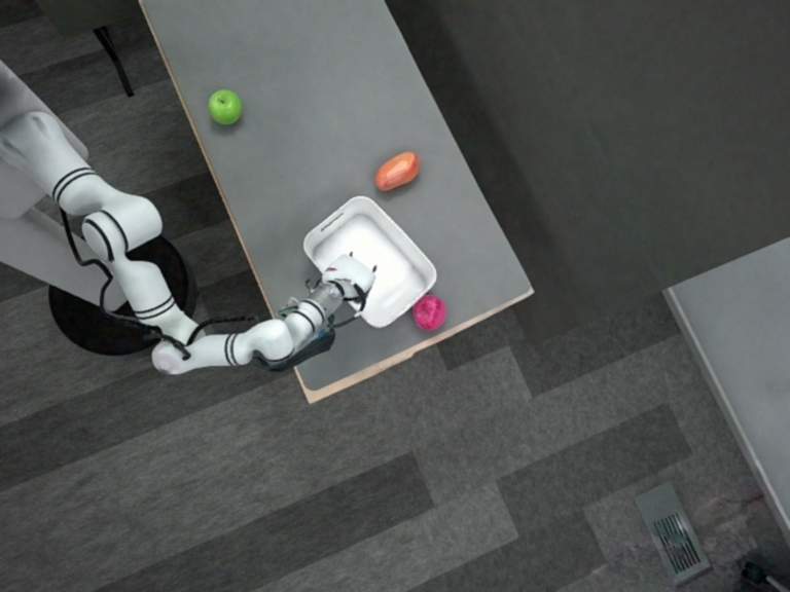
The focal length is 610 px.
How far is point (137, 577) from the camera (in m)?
2.04
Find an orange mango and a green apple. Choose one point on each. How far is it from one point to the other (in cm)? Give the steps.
Orange mango: at (402, 163), depth: about 149.6 cm
Green apple: at (221, 106), depth: about 148.1 cm
Offset across the image: about 45.9 cm
Depth offset = 149.6 - 148.1 = 1.5 cm
Straight-line distance = sqrt(offset across the image^2 + depth offset^2) = sqrt(45.9^2 + 1.5^2) = 45.9 cm
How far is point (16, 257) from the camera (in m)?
1.38
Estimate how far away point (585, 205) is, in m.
1.48
